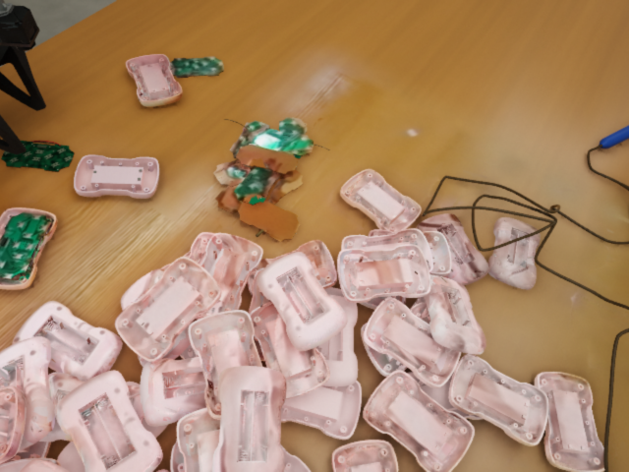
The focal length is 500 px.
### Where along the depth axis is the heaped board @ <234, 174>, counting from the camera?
58.0 centimetres

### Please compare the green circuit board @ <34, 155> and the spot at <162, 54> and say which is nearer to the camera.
the green circuit board @ <34, 155>

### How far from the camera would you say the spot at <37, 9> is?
187.2 centimetres

